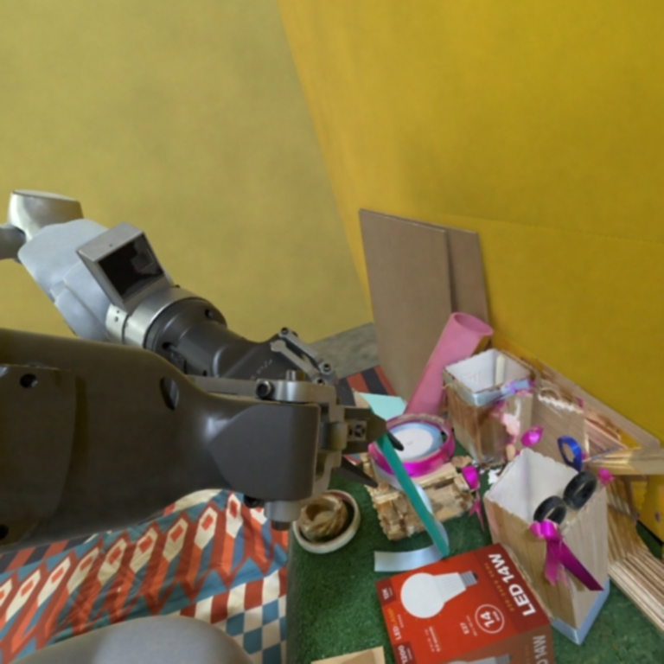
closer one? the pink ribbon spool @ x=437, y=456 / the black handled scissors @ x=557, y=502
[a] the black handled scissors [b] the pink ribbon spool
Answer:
a
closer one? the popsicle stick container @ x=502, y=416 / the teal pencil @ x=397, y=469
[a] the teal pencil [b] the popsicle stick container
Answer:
a
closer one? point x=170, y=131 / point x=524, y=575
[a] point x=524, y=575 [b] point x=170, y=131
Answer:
a
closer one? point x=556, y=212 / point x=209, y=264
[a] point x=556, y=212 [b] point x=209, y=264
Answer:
a
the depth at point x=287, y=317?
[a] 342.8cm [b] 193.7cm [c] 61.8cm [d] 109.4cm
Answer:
b
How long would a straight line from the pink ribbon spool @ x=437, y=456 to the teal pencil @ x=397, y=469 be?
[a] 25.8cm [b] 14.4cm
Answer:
a
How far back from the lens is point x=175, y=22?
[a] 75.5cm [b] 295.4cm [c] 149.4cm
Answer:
c
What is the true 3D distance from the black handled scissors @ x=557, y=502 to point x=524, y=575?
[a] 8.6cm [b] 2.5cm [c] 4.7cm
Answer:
a
